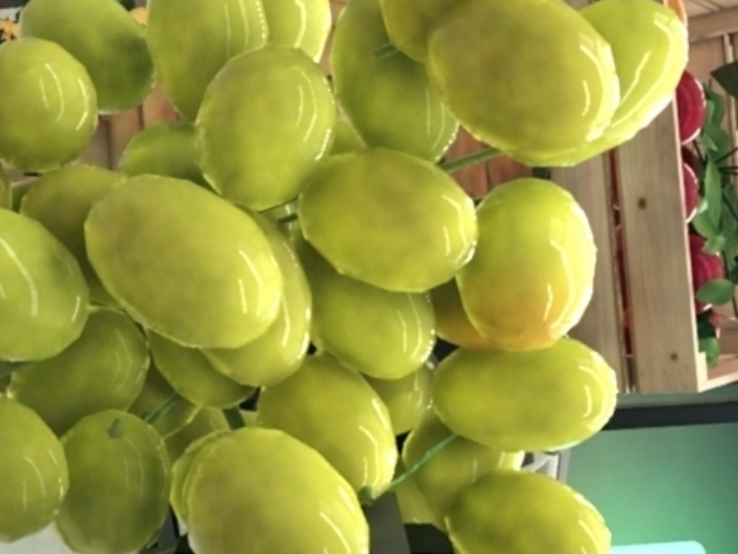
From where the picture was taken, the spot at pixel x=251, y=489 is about 11 centimetres away.
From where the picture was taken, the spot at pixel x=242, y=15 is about 16 centimetres away.
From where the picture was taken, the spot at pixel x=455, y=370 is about 16 centimetres away.
